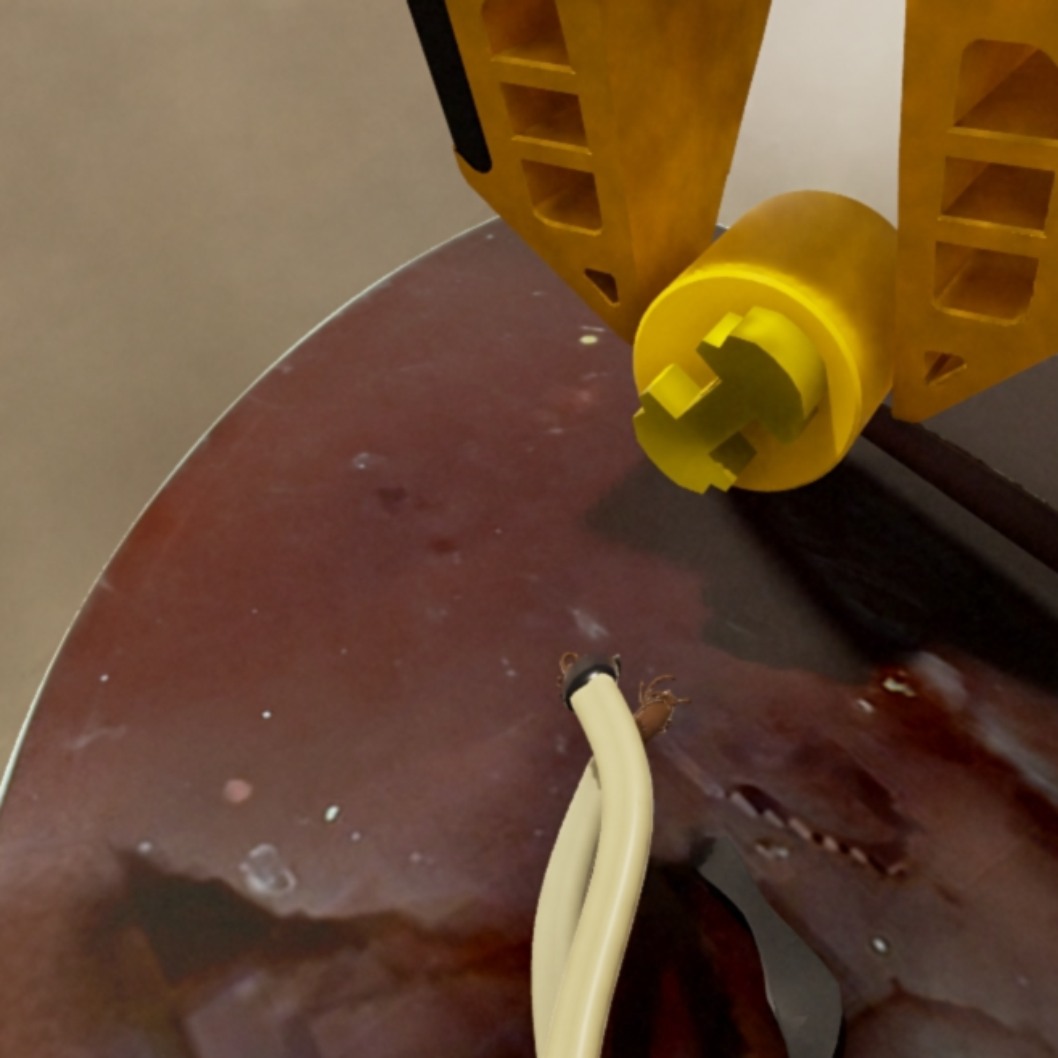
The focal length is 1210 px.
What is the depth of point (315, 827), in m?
0.156
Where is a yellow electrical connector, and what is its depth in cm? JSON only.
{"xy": [751, 370], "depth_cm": 14.3}
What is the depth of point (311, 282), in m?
0.617
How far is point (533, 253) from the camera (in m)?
0.301
